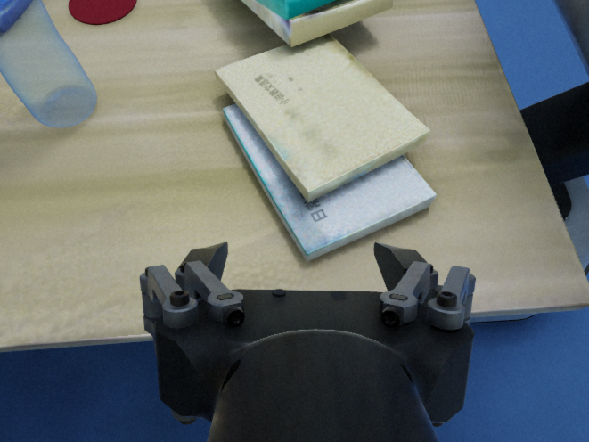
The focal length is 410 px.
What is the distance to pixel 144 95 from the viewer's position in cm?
48.2

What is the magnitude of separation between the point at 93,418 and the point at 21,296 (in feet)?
2.511

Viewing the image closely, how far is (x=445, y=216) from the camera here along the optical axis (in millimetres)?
418

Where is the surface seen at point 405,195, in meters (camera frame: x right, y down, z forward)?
(0.107, -0.024, 0.401)

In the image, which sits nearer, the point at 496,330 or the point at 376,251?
the point at 376,251

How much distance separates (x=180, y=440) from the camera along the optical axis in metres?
0.964

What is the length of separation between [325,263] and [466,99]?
26.4cm

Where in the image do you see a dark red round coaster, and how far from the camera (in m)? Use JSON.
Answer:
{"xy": [111, 6], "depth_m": 0.545}

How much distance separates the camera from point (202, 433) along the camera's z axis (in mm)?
971

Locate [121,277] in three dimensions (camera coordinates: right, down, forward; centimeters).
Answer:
(-16.4, 5.3, 38.5)

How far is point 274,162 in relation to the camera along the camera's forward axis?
422mm

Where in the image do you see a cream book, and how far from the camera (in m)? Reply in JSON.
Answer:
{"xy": [300, 91], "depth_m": 0.440}

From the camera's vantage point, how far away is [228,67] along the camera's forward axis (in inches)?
17.96

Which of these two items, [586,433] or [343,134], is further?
[586,433]

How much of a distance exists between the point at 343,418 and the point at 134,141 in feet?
1.466

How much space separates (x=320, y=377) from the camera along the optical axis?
7.6 centimetres

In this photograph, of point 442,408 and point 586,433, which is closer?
point 442,408

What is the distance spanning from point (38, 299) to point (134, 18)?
1.245ft

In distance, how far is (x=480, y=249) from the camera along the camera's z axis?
1.324 ft
